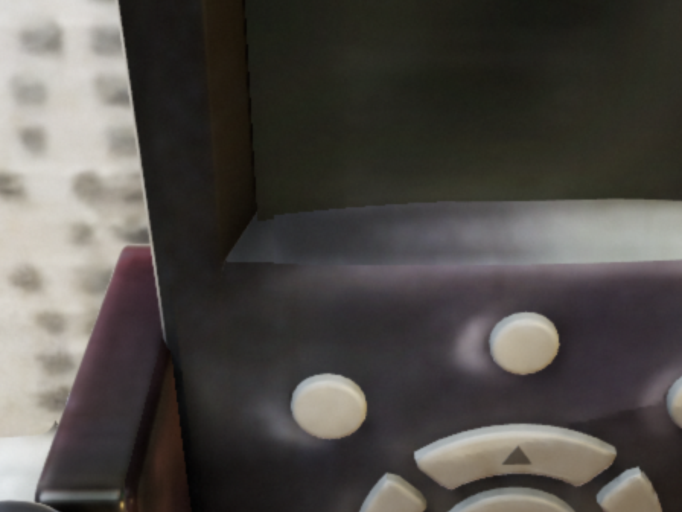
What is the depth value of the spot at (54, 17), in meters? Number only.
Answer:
0.164
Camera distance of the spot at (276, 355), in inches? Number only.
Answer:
4.1
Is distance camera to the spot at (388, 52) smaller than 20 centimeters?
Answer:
yes
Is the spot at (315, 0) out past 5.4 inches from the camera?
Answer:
no
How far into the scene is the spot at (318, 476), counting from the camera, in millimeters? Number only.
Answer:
110
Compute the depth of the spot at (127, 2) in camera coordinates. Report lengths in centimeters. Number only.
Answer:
8.9
